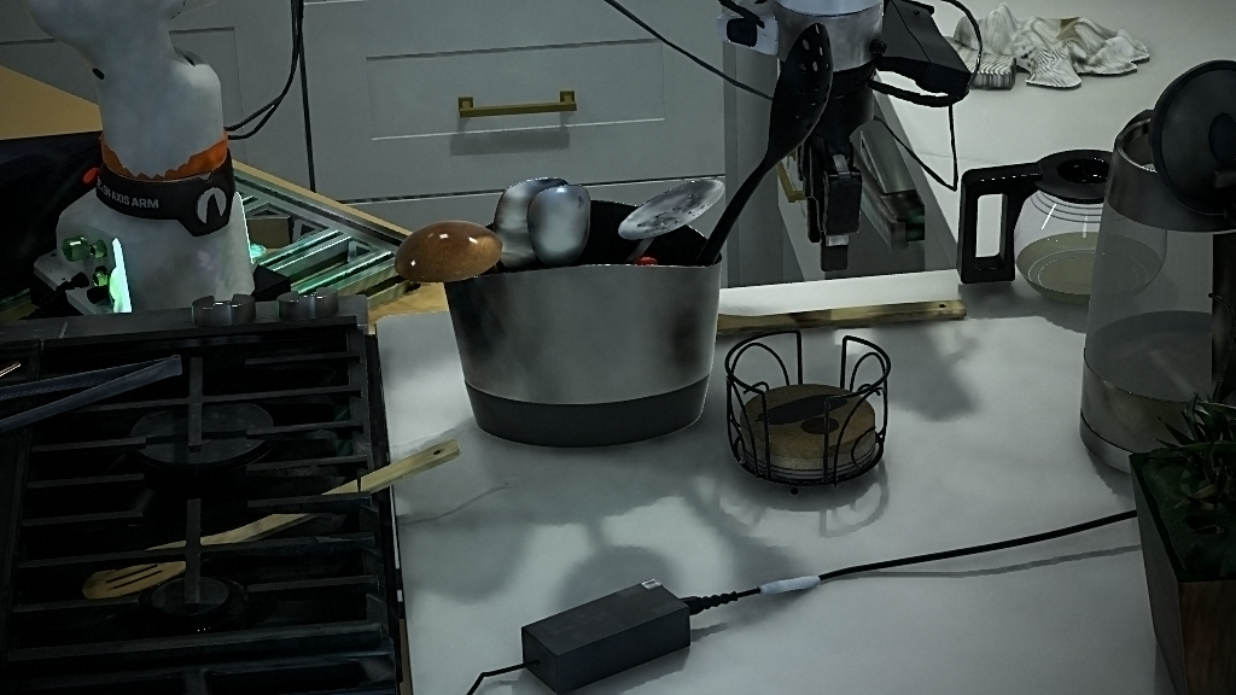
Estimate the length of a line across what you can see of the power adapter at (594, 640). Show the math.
True span ≈ 11.1 cm
Edges: (539, 661), (688, 606)
Span in the image = √((688 - 539)² + (661 - 606)²) = 159 px
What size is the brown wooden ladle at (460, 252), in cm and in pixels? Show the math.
True span ≈ 7.7 cm
Edges: (395, 252), (500, 252)
Span in the image = 500 - 395 = 105 px
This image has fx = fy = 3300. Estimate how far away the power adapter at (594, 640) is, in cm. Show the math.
Depth = focal length · true span / span in the image = 3300 · 11.1 / 159 = 230.4 cm
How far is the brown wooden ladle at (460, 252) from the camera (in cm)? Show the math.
Depth = focal length · true span / span in the image = 3300 · 7.7 / 105 = 242.0 cm
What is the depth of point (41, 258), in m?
3.182
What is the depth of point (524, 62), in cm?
412.8
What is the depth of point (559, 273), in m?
2.454
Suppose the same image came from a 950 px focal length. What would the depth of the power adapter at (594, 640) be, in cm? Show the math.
Depth = focal length · true span / span in the image = 950 · 11.1 / 159 = 66.3 cm
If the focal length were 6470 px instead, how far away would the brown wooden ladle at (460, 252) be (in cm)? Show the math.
Depth = focal length · true span / span in the image = 6470 · 7.7 / 105 = 474.5 cm
